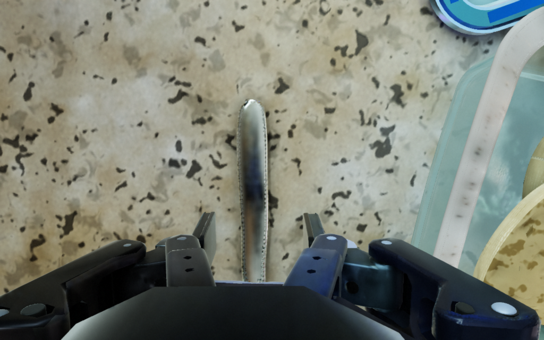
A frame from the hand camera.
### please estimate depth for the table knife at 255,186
Around 21.2 centimeters.

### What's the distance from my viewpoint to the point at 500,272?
Around 19.8 centimeters.

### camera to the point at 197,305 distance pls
Around 5.0 centimeters.

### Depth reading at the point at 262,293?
Around 5.3 centimeters.

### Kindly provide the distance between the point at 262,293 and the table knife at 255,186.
Around 15.9 centimeters.

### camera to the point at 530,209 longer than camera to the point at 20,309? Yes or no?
Yes.

